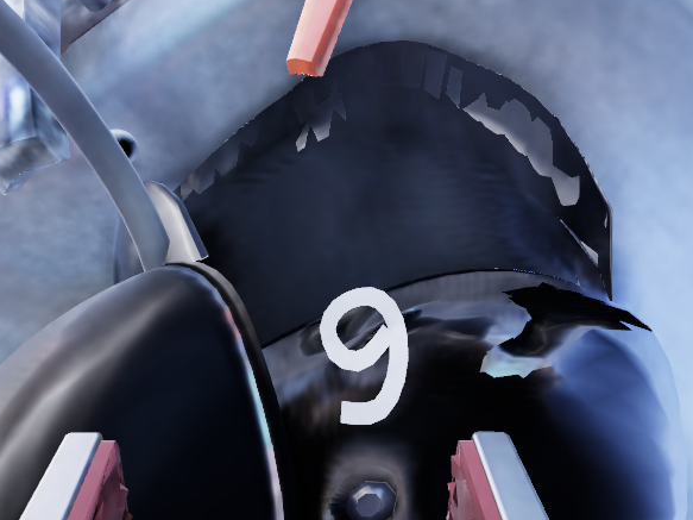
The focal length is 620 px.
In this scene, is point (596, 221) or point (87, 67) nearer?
point (596, 221)

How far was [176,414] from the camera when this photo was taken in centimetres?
14.5

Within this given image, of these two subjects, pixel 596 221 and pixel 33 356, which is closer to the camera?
pixel 33 356

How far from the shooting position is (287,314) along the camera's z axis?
0.894ft

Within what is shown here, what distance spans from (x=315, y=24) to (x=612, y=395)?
0.149 m

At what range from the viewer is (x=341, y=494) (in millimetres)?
149

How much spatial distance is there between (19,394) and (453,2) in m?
0.207

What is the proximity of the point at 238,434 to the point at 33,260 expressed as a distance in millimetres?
222

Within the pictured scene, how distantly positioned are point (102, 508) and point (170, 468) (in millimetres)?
57

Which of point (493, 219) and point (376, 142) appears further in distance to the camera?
point (376, 142)

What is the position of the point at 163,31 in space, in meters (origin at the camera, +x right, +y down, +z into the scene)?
(-0.077, -0.096, 0.257)

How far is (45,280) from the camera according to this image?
1.065ft

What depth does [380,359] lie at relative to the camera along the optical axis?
0.164 metres

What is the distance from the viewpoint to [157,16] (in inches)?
10.19

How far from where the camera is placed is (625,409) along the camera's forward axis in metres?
0.155

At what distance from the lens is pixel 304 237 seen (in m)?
0.282

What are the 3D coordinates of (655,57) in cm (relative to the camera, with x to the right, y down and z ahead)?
(9.9, -6.5, 20.7)
